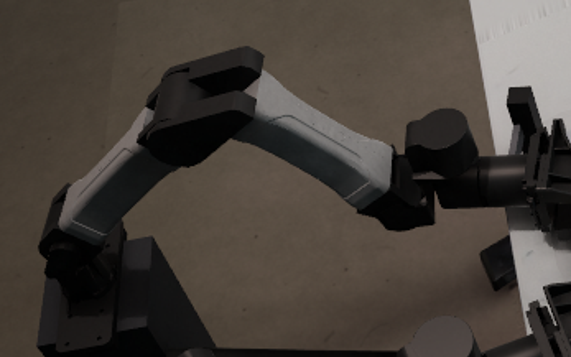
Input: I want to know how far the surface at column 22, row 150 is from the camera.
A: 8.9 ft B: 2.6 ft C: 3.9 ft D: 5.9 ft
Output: A
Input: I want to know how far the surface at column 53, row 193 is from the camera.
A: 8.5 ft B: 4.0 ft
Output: A
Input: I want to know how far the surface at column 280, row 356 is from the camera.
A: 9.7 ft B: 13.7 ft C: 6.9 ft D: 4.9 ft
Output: D
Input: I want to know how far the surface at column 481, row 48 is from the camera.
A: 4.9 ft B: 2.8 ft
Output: A
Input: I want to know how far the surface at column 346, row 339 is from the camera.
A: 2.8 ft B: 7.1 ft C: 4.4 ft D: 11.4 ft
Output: B
